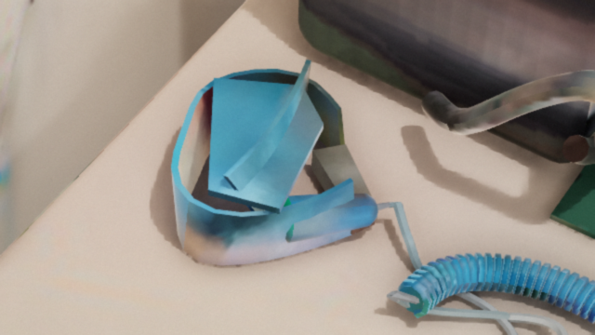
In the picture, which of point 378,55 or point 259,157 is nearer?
point 259,157

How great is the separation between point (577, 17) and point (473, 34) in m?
0.03

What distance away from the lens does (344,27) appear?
455 mm

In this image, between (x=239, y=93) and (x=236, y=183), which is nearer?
(x=236, y=183)

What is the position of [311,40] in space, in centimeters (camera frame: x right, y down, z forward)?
(0.4, -3.6, 46.6)

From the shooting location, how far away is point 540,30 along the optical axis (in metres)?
0.41

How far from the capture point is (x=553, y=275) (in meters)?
0.41

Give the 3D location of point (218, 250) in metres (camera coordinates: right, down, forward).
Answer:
(-0.020, 0.021, 0.412)

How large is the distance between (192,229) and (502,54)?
93 mm

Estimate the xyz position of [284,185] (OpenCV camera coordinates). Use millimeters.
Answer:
(-3, 4, 404)

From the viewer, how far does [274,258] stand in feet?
1.37

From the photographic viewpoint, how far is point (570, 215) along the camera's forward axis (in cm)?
43.2

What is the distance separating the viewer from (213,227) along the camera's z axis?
0.41 m

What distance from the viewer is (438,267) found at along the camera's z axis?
405mm

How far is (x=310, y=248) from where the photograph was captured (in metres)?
0.42

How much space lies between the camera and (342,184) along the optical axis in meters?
0.41

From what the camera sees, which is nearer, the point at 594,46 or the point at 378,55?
the point at 594,46

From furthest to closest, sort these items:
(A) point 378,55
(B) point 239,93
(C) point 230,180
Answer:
(A) point 378,55
(B) point 239,93
(C) point 230,180

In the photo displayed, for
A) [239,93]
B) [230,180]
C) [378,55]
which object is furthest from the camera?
[378,55]

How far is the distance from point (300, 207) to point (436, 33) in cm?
6.6

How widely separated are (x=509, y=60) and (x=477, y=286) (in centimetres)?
6.1

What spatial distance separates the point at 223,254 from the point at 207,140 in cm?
4.0

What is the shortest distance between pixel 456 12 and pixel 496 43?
13 mm
